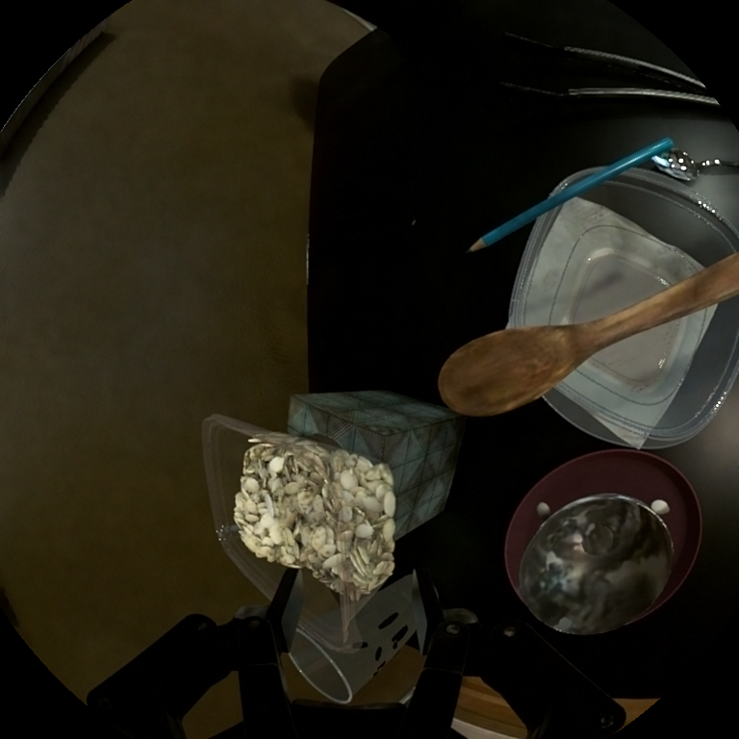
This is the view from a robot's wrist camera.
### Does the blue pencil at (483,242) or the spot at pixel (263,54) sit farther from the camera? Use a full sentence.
Comparing the spot at pixel (263,54) and the blue pencil at (483,242), the more distant object is the spot at pixel (263,54).

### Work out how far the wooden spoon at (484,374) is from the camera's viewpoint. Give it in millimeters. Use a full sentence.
The wooden spoon at (484,374) sits 175 mm from the camera.

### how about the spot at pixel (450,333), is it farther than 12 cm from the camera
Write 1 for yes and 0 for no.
1

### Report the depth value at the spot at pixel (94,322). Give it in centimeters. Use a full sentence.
The distance between the lens and the spot at pixel (94,322) is 23.4 cm.

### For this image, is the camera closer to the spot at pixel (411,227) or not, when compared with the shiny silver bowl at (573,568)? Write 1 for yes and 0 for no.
0

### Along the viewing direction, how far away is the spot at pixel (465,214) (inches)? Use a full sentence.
Relative to the camera, the spot at pixel (465,214) sits at a depth of 11.2 in.

